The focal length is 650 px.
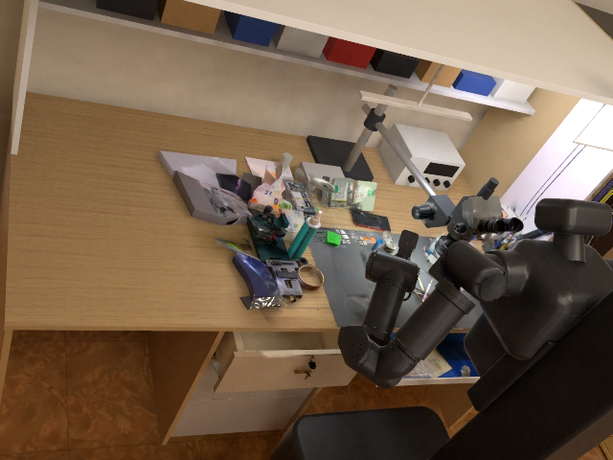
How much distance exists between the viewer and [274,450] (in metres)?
2.101

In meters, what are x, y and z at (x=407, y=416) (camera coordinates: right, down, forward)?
(0.340, 0.626, 2.188)

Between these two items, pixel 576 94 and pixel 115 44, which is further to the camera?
pixel 115 44

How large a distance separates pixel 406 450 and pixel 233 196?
0.980 m

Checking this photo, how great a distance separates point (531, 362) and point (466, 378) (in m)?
0.563

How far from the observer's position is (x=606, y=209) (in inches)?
57.31

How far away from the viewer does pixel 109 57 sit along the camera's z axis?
2013 millimetres

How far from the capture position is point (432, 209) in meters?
1.989

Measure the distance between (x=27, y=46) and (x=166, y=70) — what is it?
0.571 metres

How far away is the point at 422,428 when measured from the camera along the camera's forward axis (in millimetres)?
2177

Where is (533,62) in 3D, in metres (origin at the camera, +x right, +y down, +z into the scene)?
(0.585, -0.430, 1.673)

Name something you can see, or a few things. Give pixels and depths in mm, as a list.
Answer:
- flat grey slab [196, 199]: 1910 mm
- white orange plastic pack [276, 185]: 2011 mm
- dark green fixture [266, 247]: 1917 mm

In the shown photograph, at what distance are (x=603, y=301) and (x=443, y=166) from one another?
1210 mm

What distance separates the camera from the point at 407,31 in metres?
1.480

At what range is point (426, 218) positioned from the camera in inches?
79.04

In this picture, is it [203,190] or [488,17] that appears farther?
[203,190]

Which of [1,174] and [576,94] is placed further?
[1,174]

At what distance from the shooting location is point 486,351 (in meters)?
1.568
